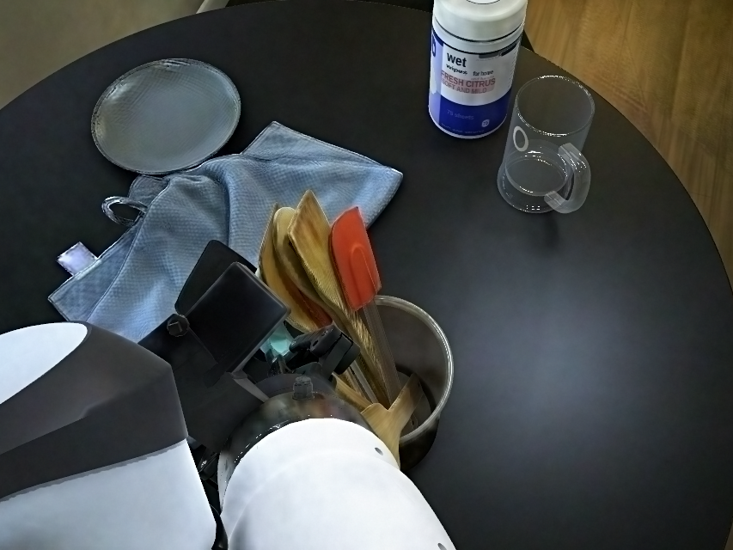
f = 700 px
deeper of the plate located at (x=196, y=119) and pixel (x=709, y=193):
Pixel (x=709, y=193)
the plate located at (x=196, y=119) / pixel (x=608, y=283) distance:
58.9 centimetres
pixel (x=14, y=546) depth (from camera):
20.3 centimetres
